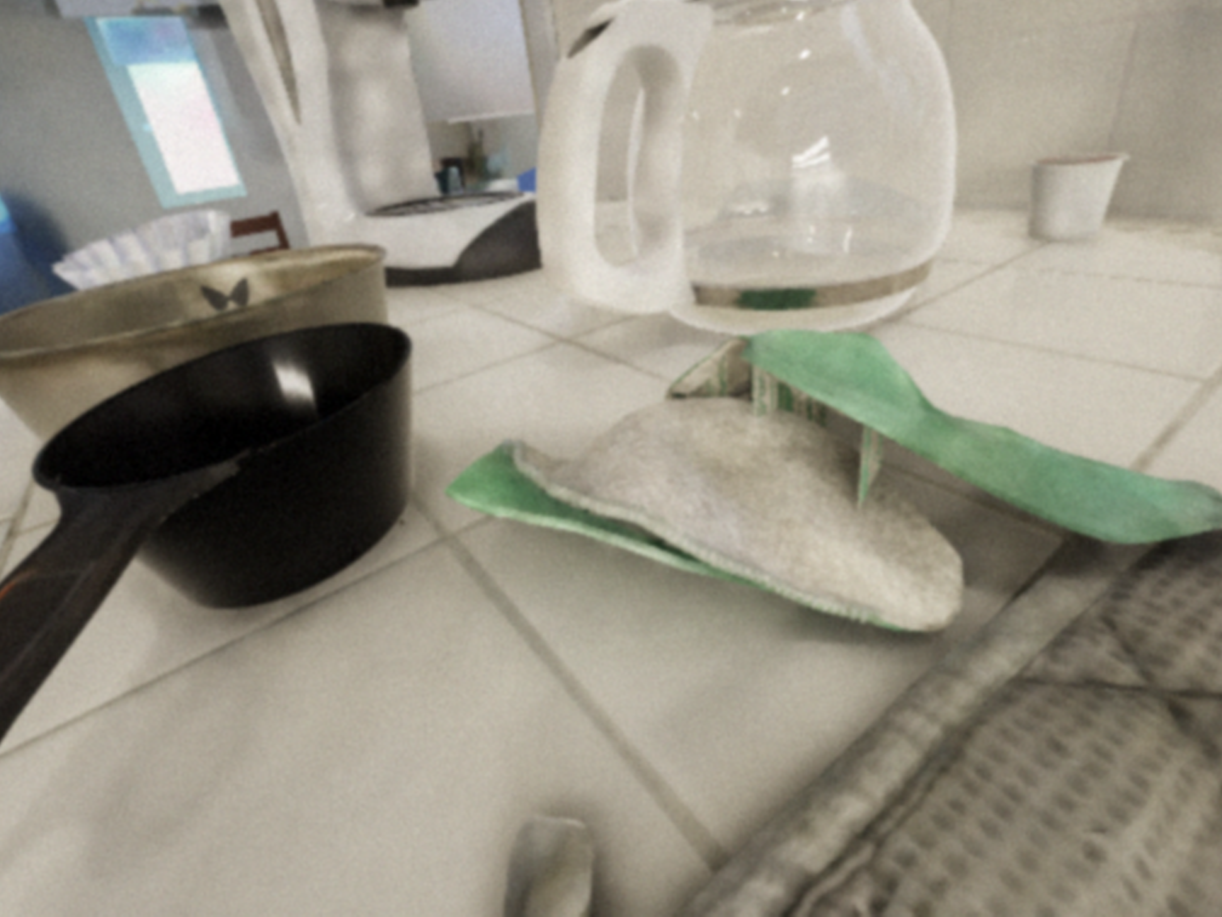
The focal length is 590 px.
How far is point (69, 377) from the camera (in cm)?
19.5
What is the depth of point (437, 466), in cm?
20.5
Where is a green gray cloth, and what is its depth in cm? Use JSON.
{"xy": [861, 547], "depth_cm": 12.6}
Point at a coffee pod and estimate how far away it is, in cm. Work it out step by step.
Location: (1072, 192)
Opposite edges: (1077, 153), (1077, 240)
Apparent size = 240 - 153 = 87 px
Real size ≈ 5.1 cm
Distance from the camera = focal length · real size / apparent size = 590 · 5.1 / 87 = 34.6 cm
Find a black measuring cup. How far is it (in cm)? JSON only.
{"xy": [253, 481], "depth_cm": 12.7}
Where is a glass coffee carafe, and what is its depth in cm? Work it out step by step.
Location: (747, 204)
Opposite edges: (538, 159), (954, 139)
Apparent size = √((954 - 538)² + (159 - 139)²) = 416 px
Real size ≈ 16.5 cm
Distance from the camera = focal length · real size / apparent size = 590 · 16.5 / 416 = 23.4 cm
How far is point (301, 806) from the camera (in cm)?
10.3
